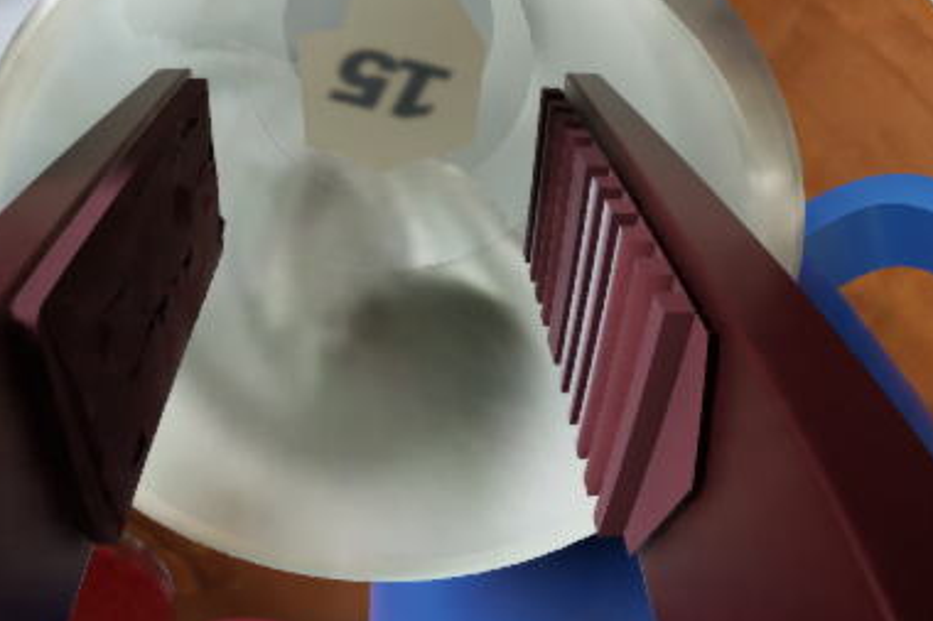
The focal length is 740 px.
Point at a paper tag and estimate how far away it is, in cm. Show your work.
Position in the image: (354, 79)
Edges: (299, 63), (480, 86)
Apparent size = sqrt((480 - 299)^2 + (86 - 63)^2) = 182 px
True size ≈ 2.8 cm
Depth = focal length * true size / apparent size = 740 * 2.8 / 182 = 11.4 cm
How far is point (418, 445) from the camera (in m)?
0.085
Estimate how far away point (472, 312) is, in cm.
10.4
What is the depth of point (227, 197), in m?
0.111
